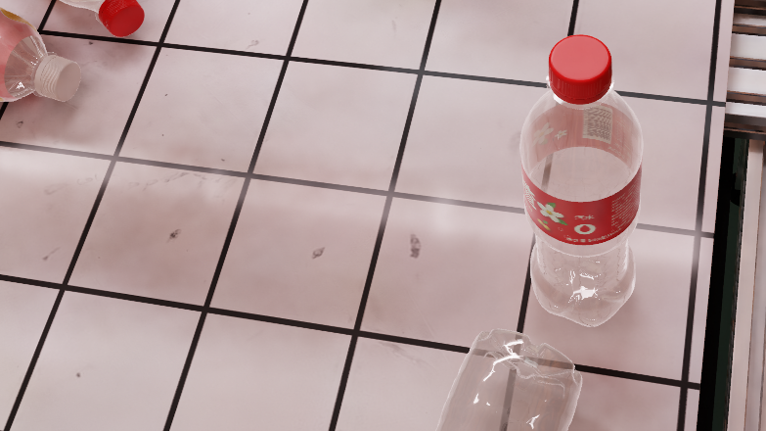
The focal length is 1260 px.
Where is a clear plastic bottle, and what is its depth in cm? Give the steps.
Location: (585, 253)
Opposite edges: (523, 198), (640, 200)
Size in the image = √((640 - 523)² + (200 - 198)²) = 117 px
Physical size ≈ 6.2 cm
Depth = focal length × physical size / size in the image = 1260 × 6.2 / 117 = 66.8 cm
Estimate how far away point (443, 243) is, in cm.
81.4
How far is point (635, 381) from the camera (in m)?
0.74
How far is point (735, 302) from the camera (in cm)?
83.9
